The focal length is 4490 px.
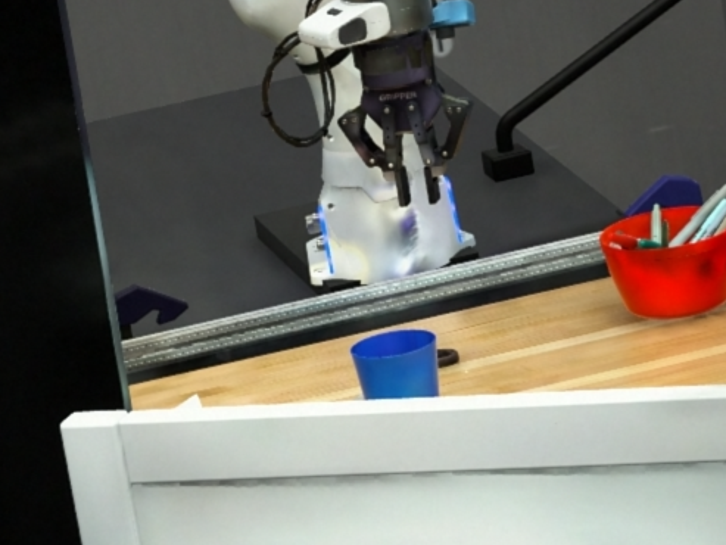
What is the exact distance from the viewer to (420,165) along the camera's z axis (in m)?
4.844

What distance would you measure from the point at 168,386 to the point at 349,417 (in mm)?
1503

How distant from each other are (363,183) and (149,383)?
409 millimetres

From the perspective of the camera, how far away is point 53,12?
135.74 inches

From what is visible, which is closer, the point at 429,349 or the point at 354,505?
the point at 354,505

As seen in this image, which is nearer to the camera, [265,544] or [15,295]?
[265,544]

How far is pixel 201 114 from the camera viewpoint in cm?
581.3

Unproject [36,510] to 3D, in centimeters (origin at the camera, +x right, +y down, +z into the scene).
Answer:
(-25.8, 18.7, 354.2)

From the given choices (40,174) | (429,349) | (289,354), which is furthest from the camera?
(289,354)

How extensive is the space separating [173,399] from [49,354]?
0.969 metres

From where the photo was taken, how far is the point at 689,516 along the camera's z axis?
2974mm

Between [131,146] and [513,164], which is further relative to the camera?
[131,146]

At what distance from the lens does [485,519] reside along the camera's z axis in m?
3.026

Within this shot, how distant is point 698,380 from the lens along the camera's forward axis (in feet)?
13.966

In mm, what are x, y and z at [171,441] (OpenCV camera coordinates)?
(-131, 116, 3085)

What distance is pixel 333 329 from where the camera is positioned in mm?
4803

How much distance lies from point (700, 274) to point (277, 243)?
0.780 m

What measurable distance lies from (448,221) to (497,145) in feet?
1.281

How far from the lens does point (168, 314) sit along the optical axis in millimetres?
4813

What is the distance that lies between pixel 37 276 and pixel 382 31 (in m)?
0.915

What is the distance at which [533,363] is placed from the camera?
4396 millimetres

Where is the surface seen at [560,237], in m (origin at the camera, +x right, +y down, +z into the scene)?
(0.218, -0.038, 4.973)

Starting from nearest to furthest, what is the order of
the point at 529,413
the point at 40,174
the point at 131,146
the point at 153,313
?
the point at 529,413 < the point at 40,174 < the point at 153,313 < the point at 131,146
